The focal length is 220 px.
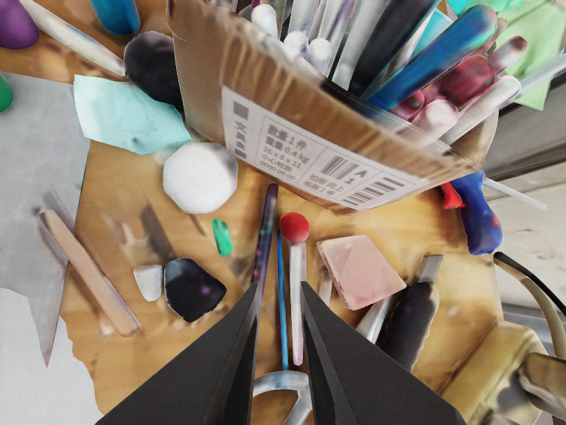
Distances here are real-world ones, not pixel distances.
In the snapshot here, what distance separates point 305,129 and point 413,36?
5.9 centimetres

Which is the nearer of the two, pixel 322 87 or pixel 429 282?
pixel 322 87

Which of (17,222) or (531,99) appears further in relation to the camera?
(531,99)

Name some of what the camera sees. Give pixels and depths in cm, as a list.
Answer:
- gray cutting mat (30, 136): 15.3 cm
- cardboard pen box (346, 157): 12.7 cm
- dark purple pen (258, 261): 16.8 cm
- wooden stick (86, 268): 14.7 cm

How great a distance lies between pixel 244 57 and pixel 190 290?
0.464 feet

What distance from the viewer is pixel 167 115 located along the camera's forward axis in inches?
7.21

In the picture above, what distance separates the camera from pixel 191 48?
110mm

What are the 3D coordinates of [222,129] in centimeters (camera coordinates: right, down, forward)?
(-4.3, -5.9, 15.8)

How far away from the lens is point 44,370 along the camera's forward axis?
0.429 ft

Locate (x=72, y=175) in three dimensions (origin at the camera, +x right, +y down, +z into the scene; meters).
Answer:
(-0.147, -0.026, 0.156)

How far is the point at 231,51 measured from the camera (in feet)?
0.33

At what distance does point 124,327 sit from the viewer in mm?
147

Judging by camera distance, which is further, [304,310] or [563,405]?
[563,405]

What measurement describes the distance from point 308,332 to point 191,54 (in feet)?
0.47

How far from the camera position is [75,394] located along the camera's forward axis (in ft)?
0.44

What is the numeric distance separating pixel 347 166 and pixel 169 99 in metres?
0.15

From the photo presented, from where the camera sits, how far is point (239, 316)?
76 mm

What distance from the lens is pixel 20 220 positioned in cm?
14.2
